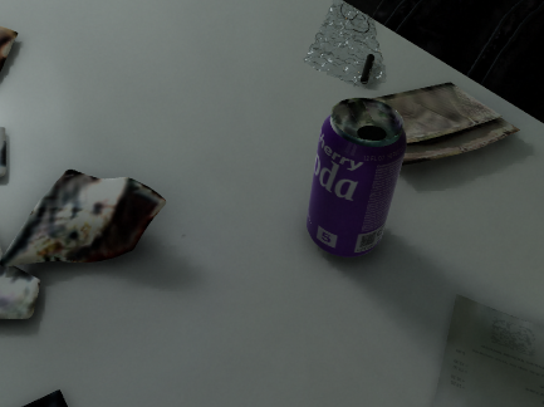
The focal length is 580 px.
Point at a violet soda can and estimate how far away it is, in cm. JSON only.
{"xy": [359, 199], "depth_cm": 42.8}
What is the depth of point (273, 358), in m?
0.399
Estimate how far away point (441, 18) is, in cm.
90.1
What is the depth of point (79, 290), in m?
0.425
